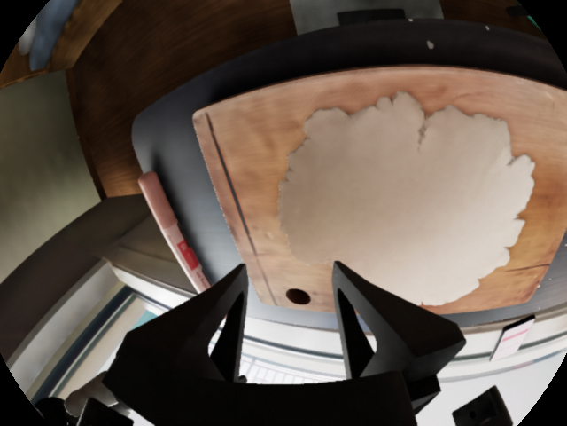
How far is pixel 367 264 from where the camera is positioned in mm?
197

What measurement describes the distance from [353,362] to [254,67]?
217 millimetres

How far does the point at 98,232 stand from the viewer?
94.9 centimetres

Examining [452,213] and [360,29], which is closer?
[360,29]

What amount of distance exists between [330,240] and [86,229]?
5.331ft

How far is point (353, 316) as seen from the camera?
3.66 inches

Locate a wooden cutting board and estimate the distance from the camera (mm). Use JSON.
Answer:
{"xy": [247, 170], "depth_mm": 192}

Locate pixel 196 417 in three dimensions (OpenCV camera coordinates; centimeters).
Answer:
(-1.7, 4.1, 2.7)

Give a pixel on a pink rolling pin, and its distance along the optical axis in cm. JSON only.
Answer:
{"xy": [151, 187], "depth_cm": 25.0}

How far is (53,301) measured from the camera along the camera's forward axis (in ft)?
1.478

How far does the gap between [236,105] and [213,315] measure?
0.159m

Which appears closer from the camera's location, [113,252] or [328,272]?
[328,272]

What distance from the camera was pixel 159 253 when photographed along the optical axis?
650mm

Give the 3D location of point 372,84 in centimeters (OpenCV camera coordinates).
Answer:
(6.1, -8.7, 12.3)

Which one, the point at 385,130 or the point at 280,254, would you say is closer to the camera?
the point at 385,130

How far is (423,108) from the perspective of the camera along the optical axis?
0.384 feet

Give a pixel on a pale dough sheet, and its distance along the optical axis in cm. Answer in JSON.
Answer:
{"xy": [446, 166], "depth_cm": 12.8}

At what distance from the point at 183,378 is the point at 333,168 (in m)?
0.158

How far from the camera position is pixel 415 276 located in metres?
0.185

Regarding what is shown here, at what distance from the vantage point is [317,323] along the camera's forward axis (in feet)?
1.040
